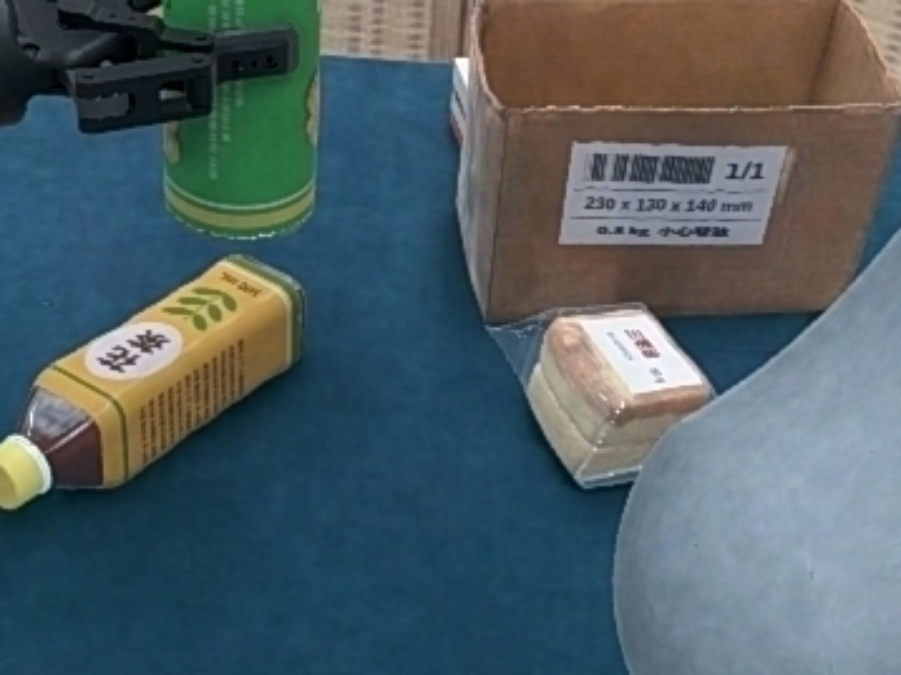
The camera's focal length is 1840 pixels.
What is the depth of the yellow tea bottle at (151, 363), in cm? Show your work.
Actual size ≈ 6.7 cm
Edges: (124, 324), (196, 428)
Size in the image = √((196 - 124)² + (428 - 324)²) = 126 px
Distance from the camera = focal length · actual size / size in the image = 1840 · 6.7 / 126 = 97.8 cm
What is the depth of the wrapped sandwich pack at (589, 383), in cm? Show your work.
Actual size ≈ 8.6 cm
Edges: (536, 419), (666, 332)
Size in the image = √((666 - 536)² + (419 - 332)²) = 156 px
Distance from the camera = focal length · actual size / size in the image = 1840 · 8.6 / 156 = 101.4 cm
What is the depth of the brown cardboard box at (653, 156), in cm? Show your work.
Actual size ≈ 25.0 cm
Edges: (460, 156), (892, 156)
Size in the image = 892 - 460 = 432 px
Distance from the camera = focal length · actual size / size in the image = 1840 · 25.0 / 432 = 106.5 cm
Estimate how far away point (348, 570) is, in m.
0.934
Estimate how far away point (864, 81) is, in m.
1.104
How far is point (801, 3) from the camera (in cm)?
114.3
